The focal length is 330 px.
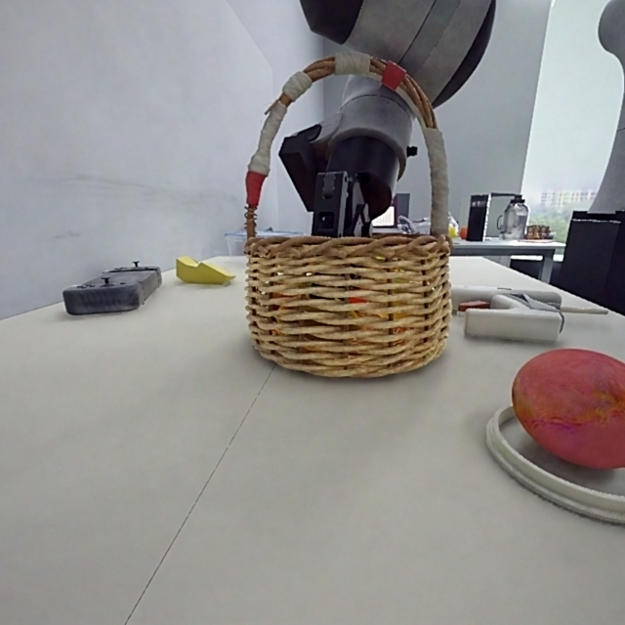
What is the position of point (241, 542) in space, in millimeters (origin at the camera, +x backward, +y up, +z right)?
(-139, -96, -30)

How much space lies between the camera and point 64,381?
0.908 feet

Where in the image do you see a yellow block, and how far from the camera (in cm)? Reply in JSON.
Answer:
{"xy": [186, 269], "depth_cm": 63.6}

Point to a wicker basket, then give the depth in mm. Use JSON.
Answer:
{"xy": [424, 263], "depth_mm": 269}

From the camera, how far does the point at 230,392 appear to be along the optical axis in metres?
0.256

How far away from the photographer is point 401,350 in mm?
265

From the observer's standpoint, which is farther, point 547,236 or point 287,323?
point 547,236

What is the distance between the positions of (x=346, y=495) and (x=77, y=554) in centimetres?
11.5

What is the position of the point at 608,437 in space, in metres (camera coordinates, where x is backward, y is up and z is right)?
(-0.149, -0.055, 0.132)

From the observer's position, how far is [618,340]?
0.341m

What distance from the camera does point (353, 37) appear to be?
0.986ft

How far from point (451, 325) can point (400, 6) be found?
0.305 meters

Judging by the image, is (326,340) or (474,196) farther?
(474,196)

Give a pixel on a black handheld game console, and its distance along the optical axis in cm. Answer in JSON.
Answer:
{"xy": [135, 291], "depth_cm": 46.9}

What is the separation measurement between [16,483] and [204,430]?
0.094 m

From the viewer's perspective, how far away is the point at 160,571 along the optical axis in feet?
0.422

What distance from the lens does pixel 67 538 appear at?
142 mm

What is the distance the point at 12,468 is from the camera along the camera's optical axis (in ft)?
0.599

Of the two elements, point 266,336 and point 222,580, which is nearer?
point 222,580

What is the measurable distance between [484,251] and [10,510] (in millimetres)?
1832
